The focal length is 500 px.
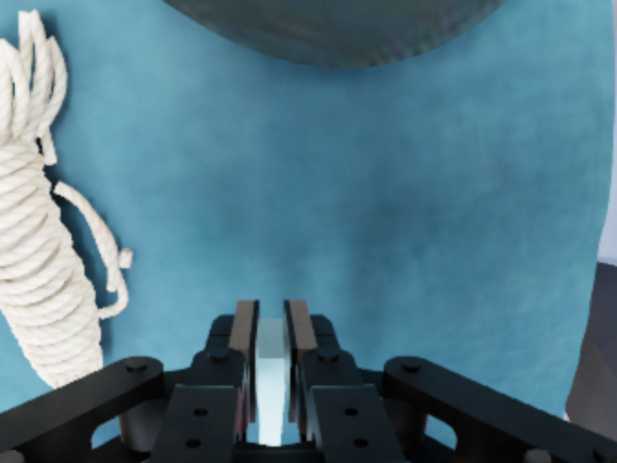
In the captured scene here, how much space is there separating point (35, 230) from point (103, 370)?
9.5 cm

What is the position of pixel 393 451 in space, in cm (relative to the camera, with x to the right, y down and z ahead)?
(1.4, 3.3, 7.1)

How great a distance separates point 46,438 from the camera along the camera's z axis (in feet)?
0.248

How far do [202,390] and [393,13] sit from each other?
0.124 metres

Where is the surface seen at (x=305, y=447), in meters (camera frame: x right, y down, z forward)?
(0.000, 0.038, 0.082)

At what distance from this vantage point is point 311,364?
0.109 meters

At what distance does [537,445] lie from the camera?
0.253ft

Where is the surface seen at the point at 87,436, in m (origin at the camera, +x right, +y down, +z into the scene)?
(-0.042, 0.040, 0.084)

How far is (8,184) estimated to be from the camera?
149 mm

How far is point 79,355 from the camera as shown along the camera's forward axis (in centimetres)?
19.7

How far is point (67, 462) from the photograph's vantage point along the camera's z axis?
0.262 ft

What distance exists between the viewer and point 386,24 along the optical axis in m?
0.150

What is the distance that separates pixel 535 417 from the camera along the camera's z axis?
0.086m

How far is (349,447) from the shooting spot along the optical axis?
0.236ft
